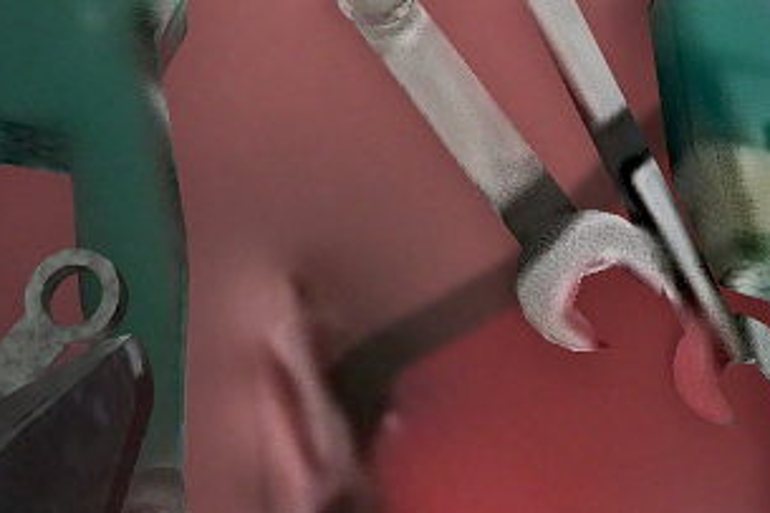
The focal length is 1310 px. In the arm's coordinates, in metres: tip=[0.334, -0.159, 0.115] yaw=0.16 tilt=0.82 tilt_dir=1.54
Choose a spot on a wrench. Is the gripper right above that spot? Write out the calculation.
Wrench: pixel (715, 344)
Where the gripper would land: (514, 506)
Gap right in the picture ≈ 0.041 m
Gap up in the picture ≈ 0.030 m
Picture right, in the arm's axes = (cos(yaw), sin(yaw)) = (cos(0.16), sin(0.16)) = (0.987, 0.159)
Picture up, in the arm's axes = (-sin(yaw), cos(yaw)) = (-0.159, 0.987)
Move = gap right * picture right + gap up * picture up = 0.041 * (0.987, 0.159) + 0.030 * (-0.159, 0.987) = (0.036, 0.036) m
New position = tip + move = (0.334, -0.159) + (0.036, 0.036) = (0.370, -0.123) m
Distance to move = sqrt(0.036^2 + 0.036^2) = 0.051 m
Lined up (within 0.02 m)? 0.051 >= 0.02, so no
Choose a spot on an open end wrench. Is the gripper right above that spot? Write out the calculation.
Open end wrench: pixel (576, 251)
Where the gripper would land: (514, 506)
Gap right in the picture ≈ 0.015 m
Gap up in the picture ≈ 0.049 m
Picture right, in the arm's axes = (cos(yaw), sin(yaw)) = (cos(0.16), sin(0.16)) = (0.987, 0.159)
Picture up, in the arm's axes = (-sin(yaw), cos(yaw)) = (-0.159, 0.987)
Move = gap right * picture right + gap up * picture up = 0.015 * (0.987, 0.159) + 0.049 * (-0.159, 0.987) = (0.007, 0.051) m
New position = tip + move = (0.334, -0.159) + (0.007, 0.051) = (0.341, -0.108) m
Distance to move = sqrt(0.007^2 + 0.051^2) = 0.051 m
Lined up (within 0.02 m)? 0.051 >= 0.02, so no
